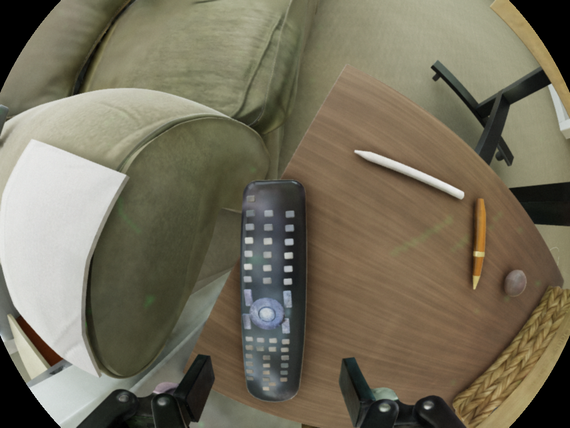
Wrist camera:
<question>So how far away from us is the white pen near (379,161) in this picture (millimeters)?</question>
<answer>It's about 170 mm away.</answer>
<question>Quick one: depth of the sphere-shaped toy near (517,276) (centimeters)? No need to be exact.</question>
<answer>It's 14 cm away.</answer>
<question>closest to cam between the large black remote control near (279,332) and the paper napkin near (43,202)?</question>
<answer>The paper napkin is nearer the lens.</answer>
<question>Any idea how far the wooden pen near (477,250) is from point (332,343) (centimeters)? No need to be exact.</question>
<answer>18 cm or so.</answer>
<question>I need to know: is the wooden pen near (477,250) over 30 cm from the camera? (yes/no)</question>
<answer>No</answer>
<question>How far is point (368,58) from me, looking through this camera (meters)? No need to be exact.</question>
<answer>Roughly 0.76 m from the viewpoint.</answer>
